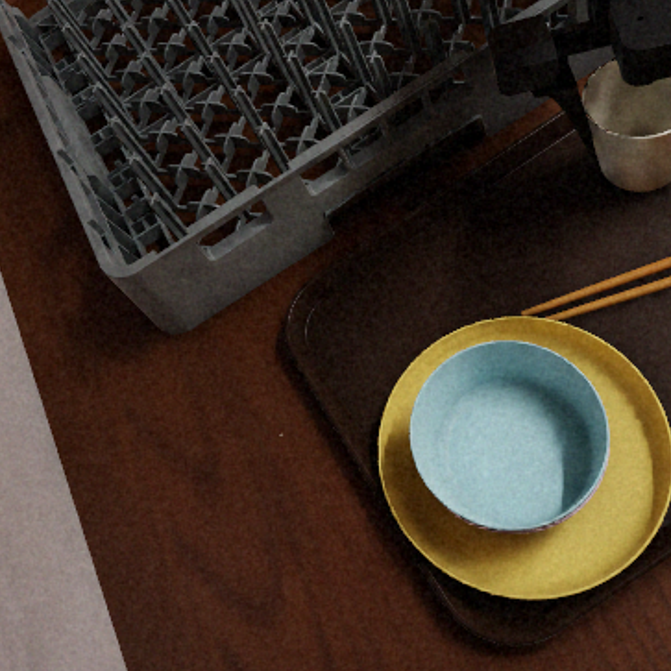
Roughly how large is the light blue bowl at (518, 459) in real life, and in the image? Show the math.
Real size ≈ 11.9 cm
Edges: (441, 502), (576, 368)
Apparent size = √((576 − 441)² + (502 − 368)²) = 190 px
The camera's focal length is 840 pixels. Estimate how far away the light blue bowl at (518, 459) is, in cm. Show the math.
Distance from the camera = focal length × real size / apparent size = 840 × 11.9 / 190 = 52.6 cm
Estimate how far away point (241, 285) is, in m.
0.71
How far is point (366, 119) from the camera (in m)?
0.64
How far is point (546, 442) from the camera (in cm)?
55.0
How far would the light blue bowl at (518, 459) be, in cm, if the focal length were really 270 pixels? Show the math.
Distance from the camera = focal length × real size / apparent size = 270 × 11.9 / 190 = 16.9 cm
